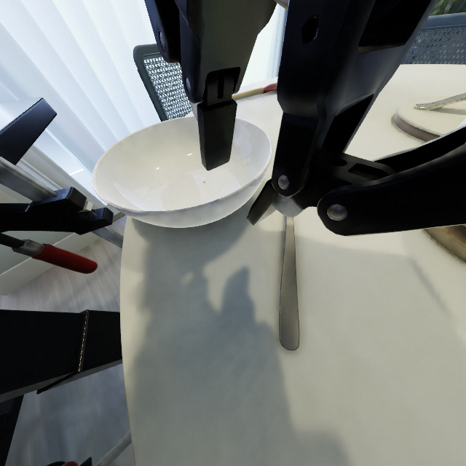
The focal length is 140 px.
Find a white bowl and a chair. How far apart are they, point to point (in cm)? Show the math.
White bowl: at (174, 181), depth ~ 18.9 cm
Chair: at (432, 22), depth ~ 54.4 cm
Offset in the image plane ~ 116.7 cm
Depth offset = 54.4 - 18.9 = 35.5 cm
Distance = sqrt(offset in the image plane**2 + depth offset**2) = sqrt(116.7**2 + 35.5**2) = 122.0 cm
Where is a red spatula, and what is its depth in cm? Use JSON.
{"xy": [258, 92], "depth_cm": 39.2}
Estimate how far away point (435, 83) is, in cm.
36.7
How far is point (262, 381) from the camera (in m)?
0.086
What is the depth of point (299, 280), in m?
0.117
